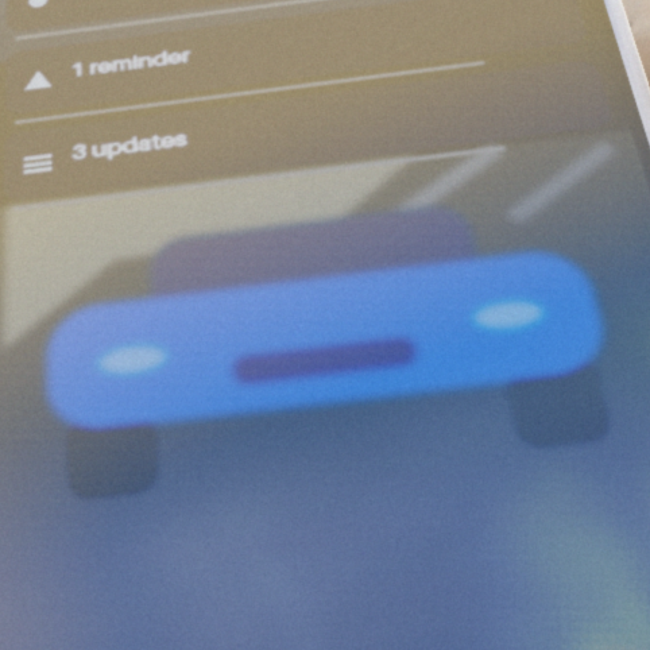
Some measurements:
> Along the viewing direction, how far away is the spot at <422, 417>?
12.8 centimetres
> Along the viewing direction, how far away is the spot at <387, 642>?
11.6 centimetres
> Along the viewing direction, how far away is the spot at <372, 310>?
13.5 centimetres
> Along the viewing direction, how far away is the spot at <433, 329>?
13.3 centimetres
